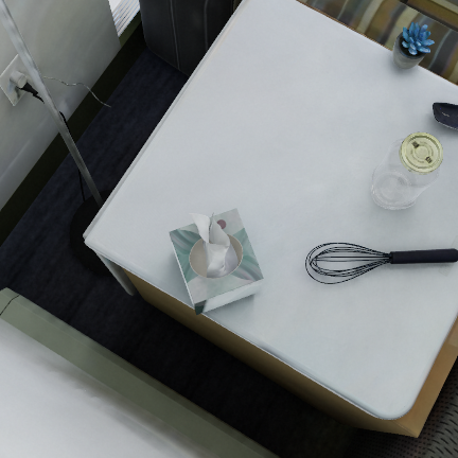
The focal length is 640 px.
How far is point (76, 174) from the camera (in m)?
1.828
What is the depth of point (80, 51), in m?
1.582
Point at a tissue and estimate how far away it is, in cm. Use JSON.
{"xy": [224, 262], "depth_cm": 93.7}
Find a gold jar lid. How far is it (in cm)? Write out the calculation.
Pixel: (428, 153)
Opposite edges: (398, 153), (442, 153)
Size in pixels = 442 − 398 = 44 px
True size ≈ 6.7 cm
Distance = focal length × true size ÷ size in pixels = 640 × 6.7 ÷ 44 = 97.5 cm
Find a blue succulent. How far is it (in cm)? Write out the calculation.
Pixel: (417, 43)
Opposite edges: (399, 33), (423, 58)
Size in pixels = √((423 − 399)² + (58 − 33)²) = 35 px
True size ≈ 6.2 cm
Distance = focal length × true size ÷ size in pixels = 640 × 6.2 ÷ 35 = 113.4 cm
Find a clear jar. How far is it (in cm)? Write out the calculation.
Pixel: (405, 190)
Opposite edges: (381, 163), (419, 193)
Size in pixels = √((419 − 381)² + (193 − 163)²) = 48 px
True size ≈ 8.0 cm
Distance = focal length × true size ÷ size in pixels = 640 × 8.0 ÷ 48 = 106.7 cm
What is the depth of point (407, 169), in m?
0.964
